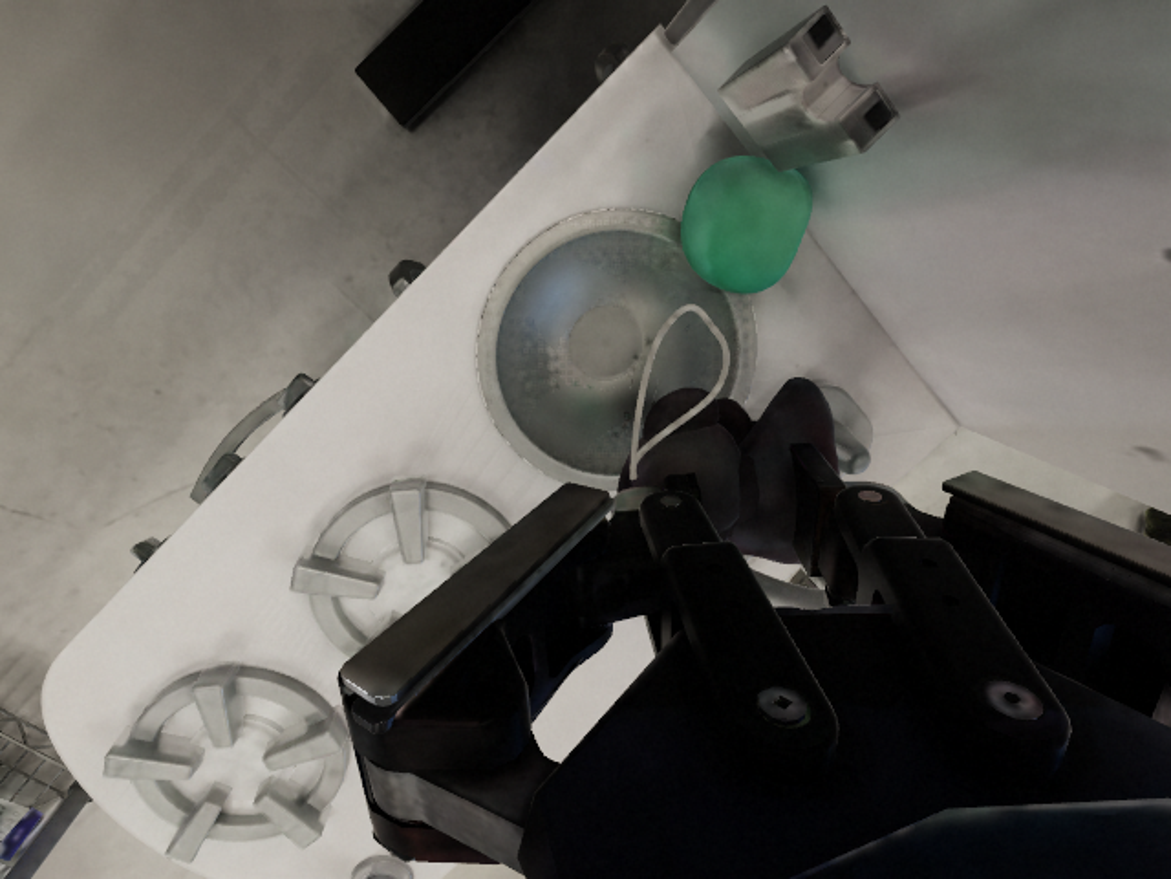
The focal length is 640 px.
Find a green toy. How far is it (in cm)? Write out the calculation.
Pixel: (743, 231)
Opposite edges: (686, 203), (799, 243)
Apparent size = √((799 - 686)² + (243 - 203)²) = 120 px
Physical size ≈ 5.9 cm
Depth = focal length · physical size / apparent size = 640 · 5.9 / 120 = 31.5 cm
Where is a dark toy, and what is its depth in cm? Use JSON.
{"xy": [745, 469], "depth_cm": 15.2}
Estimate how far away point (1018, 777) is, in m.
0.069
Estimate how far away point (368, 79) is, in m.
0.665
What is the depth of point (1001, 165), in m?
0.199
